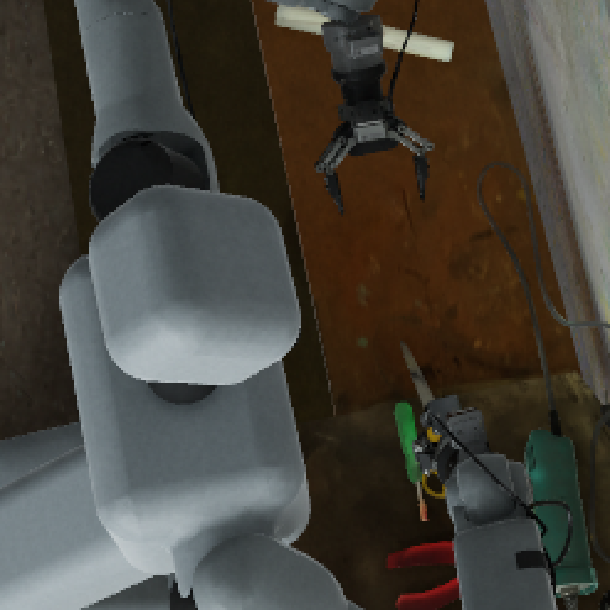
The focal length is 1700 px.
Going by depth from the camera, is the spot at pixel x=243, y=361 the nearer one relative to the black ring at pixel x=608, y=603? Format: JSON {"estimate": true}
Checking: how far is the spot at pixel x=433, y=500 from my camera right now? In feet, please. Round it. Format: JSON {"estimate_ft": 7}
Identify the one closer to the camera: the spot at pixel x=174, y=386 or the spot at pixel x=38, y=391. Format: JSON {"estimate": "spot at pixel x=174, y=386"}
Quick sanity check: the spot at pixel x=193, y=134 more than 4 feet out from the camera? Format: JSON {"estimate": true}
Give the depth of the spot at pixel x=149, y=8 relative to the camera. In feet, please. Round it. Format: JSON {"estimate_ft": 6}
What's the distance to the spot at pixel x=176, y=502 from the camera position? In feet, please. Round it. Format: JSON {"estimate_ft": 5}
